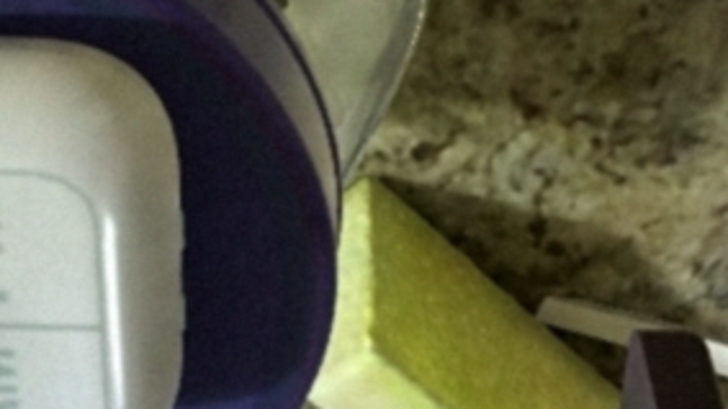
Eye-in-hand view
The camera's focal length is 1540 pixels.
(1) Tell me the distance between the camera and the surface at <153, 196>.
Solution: Approximately 17.0cm
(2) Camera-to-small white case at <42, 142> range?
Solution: Approximately 16.2cm
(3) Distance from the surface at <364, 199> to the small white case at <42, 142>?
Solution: Approximately 23.3cm
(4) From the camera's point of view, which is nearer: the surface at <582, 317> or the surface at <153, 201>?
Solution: The surface at <153, 201>
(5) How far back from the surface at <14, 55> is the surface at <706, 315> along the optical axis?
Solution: Approximately 26.8cm
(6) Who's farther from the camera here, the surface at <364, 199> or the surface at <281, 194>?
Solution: The surface at <364, 199>
